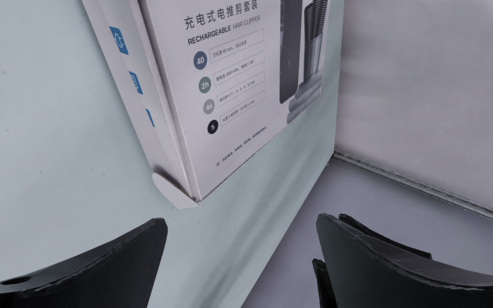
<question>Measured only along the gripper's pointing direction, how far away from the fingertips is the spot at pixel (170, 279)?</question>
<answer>7.8 centimetres</answer>
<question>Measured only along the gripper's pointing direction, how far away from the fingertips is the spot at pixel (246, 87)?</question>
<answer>14.1 centimetres</answer>
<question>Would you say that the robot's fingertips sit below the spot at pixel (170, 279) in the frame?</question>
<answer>no</answer>
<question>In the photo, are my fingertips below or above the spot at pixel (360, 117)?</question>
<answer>below</answer>
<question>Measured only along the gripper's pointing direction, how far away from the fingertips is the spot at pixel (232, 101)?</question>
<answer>12.4 centimetres</answer>
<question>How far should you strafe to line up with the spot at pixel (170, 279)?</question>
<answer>left by 11.1 centimetres</answer>
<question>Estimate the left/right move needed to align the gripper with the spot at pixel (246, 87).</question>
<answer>right by 0.6 centimetres</answer>
